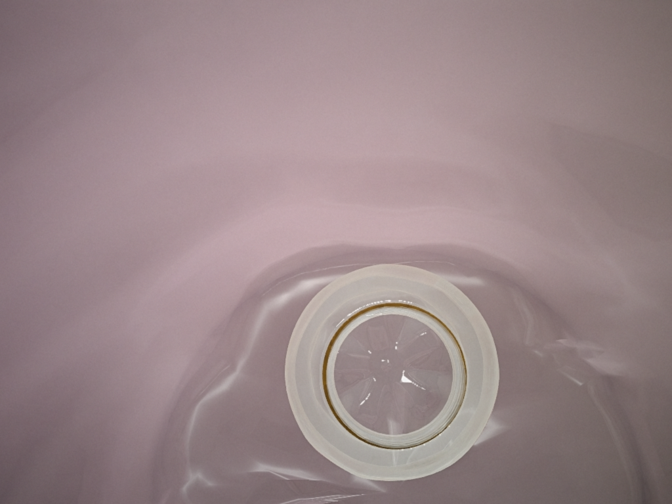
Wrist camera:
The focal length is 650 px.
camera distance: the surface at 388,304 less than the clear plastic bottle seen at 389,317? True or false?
True
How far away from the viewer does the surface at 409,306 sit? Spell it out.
One hundred thirty-six millimetres
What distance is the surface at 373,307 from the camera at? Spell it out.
One hundred thirty-six millimetres
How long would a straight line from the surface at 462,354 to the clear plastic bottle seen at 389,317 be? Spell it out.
One hundred forty-five millimetres
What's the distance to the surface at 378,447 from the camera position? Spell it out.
One hundred thirty-two millimetres
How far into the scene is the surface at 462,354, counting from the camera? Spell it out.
One hundred thirty-four millimetres
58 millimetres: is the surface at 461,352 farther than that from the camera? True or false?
True
